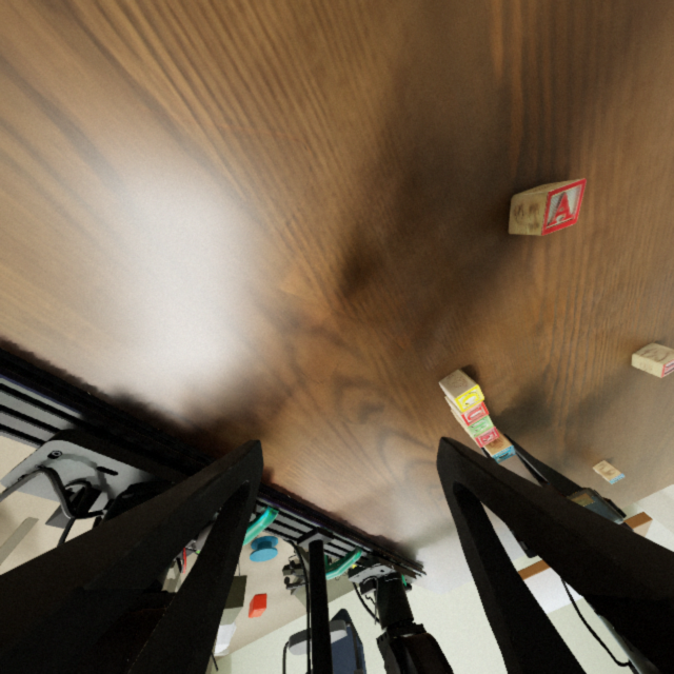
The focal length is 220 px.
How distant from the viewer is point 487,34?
13.2cm

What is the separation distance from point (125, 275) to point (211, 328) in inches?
2.51

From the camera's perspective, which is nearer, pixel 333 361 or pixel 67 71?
pixel 67 71

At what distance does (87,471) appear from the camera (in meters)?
0.17

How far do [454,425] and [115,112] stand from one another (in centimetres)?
42.9

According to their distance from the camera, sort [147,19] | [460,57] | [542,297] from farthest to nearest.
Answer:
1. [542,297]
2. [460,57]
3. [147,19]

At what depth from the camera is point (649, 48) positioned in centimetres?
15.0

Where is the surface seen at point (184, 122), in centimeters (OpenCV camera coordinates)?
(-8.8, -12.4, 12.5)

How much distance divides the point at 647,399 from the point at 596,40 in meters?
0.54

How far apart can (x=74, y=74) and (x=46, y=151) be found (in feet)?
0.14

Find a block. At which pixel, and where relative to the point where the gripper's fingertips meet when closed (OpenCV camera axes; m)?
(456, 383), offset (0.132, 0.006, 0.158)

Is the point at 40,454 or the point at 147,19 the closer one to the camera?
the point at 147,19

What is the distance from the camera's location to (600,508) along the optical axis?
0.593 feet

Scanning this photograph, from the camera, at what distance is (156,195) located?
0.451ft

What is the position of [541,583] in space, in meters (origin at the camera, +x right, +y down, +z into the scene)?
(0.998, 1.203, 1.057)

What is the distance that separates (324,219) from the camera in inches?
6.34

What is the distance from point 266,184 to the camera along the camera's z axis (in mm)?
145

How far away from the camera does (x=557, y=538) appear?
40mm
